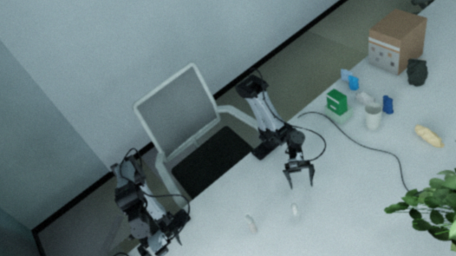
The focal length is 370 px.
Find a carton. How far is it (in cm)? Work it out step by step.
Position in the image: (392, 56)
Edge pixels: (387, 71), (404, 11)
Apparent size = sqrt((404 - 387)^2 + (71 - 11)^2) = 62 px
True size ≈ 30.4 cm
Distance from the camera = focal length * true size / apparent size = 370 * 30.4 / 62 = 181.4 cm
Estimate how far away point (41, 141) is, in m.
2.533
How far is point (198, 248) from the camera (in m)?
1.583
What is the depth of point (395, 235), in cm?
138.6
